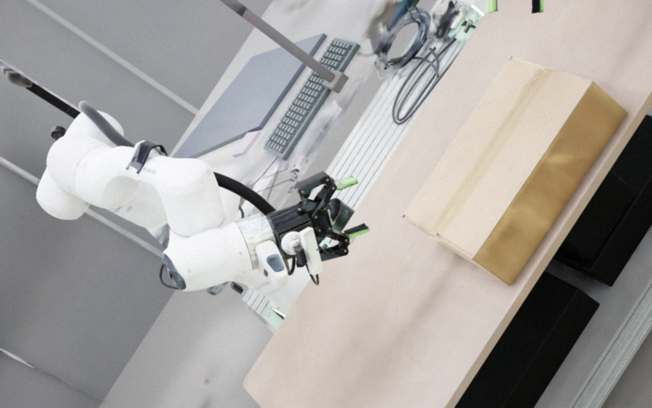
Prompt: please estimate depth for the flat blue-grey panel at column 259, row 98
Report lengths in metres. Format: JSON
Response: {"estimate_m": 3.16}

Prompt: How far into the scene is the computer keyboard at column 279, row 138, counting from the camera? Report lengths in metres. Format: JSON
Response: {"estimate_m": 2.91}

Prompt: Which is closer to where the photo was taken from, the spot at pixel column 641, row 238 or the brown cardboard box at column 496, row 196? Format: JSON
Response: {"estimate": "brown cardboard box at column 496, row 196"}

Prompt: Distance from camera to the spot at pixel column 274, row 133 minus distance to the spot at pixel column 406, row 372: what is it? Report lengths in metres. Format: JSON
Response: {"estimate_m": 1.04}

